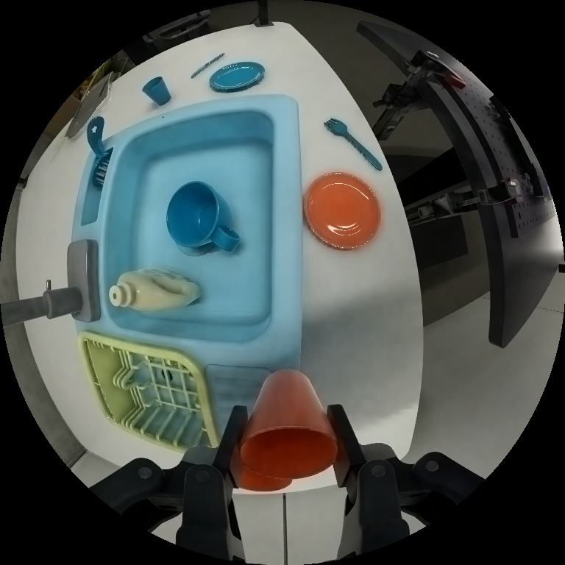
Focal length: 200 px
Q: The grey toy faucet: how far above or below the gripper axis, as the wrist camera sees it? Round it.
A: 8 cm up
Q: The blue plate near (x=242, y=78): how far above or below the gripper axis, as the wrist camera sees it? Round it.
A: 41 cm up
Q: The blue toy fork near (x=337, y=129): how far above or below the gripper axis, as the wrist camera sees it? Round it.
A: 27 cm up
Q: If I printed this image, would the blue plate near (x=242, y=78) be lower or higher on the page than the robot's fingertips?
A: higher
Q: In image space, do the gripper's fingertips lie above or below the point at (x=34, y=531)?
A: above
